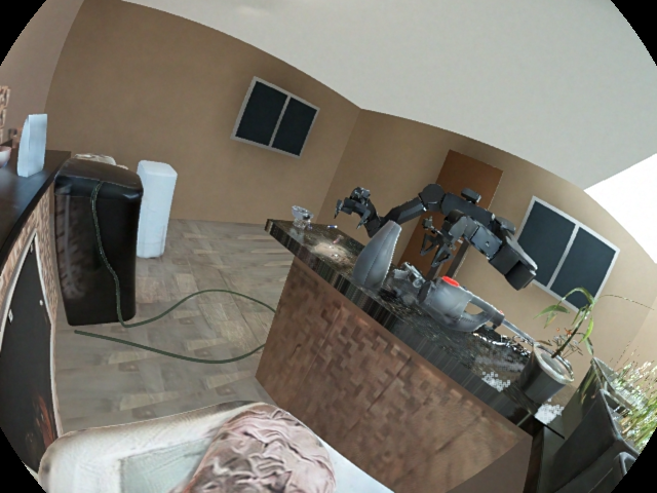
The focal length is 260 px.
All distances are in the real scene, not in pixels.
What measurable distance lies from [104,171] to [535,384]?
6.279 ft

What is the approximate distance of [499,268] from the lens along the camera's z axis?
0.756 m

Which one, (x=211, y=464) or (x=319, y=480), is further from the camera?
(x=319, y=480)

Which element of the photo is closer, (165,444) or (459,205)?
(165,444)

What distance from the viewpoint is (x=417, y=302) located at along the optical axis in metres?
0.665

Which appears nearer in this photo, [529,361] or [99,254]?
[529,361]

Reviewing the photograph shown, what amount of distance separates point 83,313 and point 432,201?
2055mm

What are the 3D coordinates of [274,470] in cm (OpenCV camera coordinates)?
(-7.5, 31.2, 25.8)

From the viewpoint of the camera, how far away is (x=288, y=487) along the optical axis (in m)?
0.237

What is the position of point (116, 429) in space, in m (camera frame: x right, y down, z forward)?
(-0.328, 0.284, 0.229)

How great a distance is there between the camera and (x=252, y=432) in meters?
0.319

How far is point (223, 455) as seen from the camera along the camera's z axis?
25.8 cm

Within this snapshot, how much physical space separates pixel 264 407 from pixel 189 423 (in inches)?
5.52

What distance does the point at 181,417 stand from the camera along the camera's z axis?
32.0 cm

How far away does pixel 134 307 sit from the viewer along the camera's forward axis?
51.05 inches

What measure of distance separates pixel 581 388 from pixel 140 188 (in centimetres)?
187.1

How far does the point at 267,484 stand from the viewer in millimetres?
233
